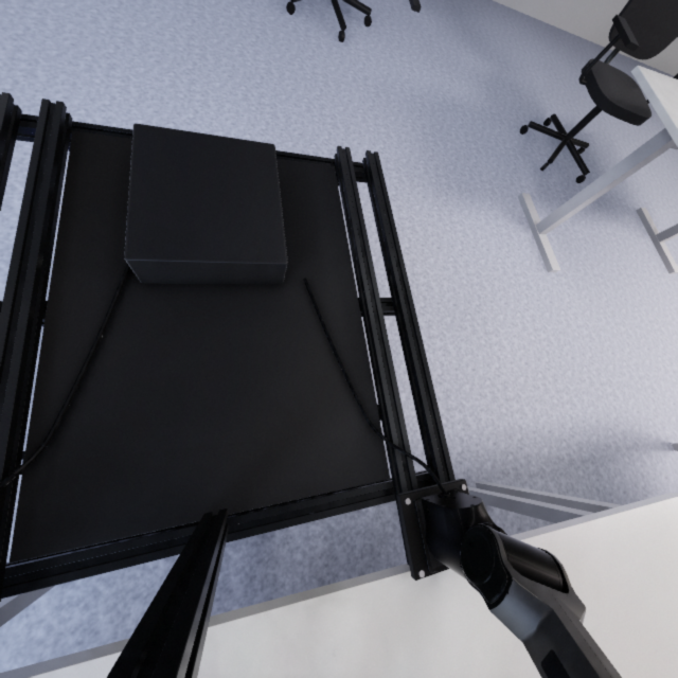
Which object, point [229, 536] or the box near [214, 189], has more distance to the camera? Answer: The box near [214, 189]
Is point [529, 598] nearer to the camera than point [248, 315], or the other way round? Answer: Point [529, 598]
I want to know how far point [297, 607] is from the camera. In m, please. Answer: 0.389 m
